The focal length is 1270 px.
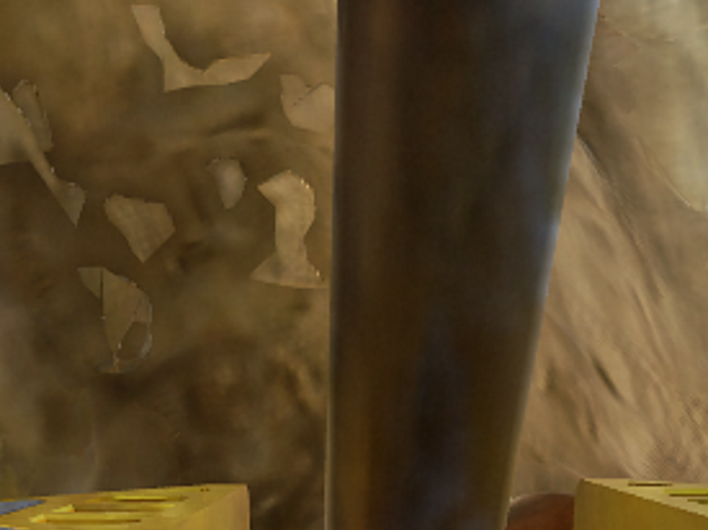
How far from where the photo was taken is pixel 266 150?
0.22m

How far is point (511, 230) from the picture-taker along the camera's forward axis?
0.13 m

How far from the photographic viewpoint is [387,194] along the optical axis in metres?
0.13

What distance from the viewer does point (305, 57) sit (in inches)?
8.45

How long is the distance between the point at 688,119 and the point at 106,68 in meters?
0.11

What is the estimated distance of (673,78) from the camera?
0.14 meters

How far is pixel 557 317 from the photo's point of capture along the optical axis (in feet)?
0.70

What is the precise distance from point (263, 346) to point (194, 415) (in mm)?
20

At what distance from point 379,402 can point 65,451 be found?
0.10 m

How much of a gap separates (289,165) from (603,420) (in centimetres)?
7.2

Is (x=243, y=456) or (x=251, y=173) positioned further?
(x=243, y=456)

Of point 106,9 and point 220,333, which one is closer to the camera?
point 106,9

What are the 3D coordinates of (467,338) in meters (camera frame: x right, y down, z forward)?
(0.012, 0.008, 0.139)

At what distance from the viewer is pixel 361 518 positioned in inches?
6.31

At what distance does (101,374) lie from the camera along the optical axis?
0.766ft

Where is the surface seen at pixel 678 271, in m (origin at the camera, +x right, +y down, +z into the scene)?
(0.041, 0.001, 0.160)

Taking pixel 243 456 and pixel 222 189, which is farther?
pixel 243 456
